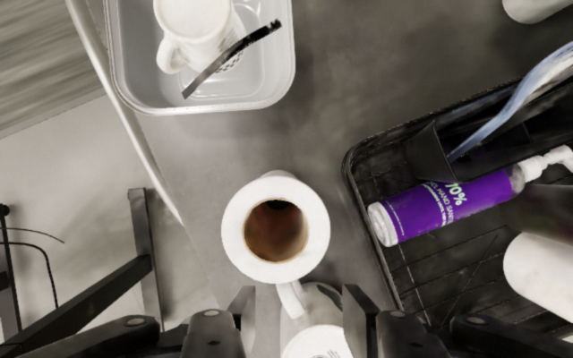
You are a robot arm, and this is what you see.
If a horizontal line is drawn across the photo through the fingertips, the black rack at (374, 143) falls above it.
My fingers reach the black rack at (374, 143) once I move 7.9 centimetres right, 10.6 centimetres up and 15.2 centimetres forward.
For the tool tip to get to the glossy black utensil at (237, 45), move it 5.6 centimetres left, 21.4 centimetres up and 16.5 centimetres forward.
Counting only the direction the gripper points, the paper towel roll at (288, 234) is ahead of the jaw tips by 10.9 centimetres.
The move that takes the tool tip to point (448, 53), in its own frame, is 19.7 centimetres right, 23.9 centimetres up and 22.8 centimetres forward.
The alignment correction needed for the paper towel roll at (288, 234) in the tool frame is 0.4 centimetres left and 2.4 centimetres up.
